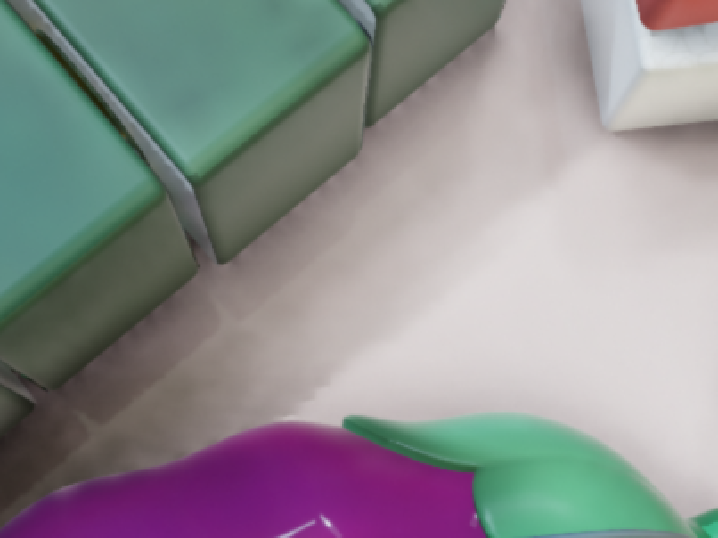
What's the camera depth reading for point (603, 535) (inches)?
4.8 inches
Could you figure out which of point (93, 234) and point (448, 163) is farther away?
point (448, 163)
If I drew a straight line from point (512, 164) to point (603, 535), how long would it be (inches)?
2.1 inches
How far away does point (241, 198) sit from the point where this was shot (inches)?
5.4 inches
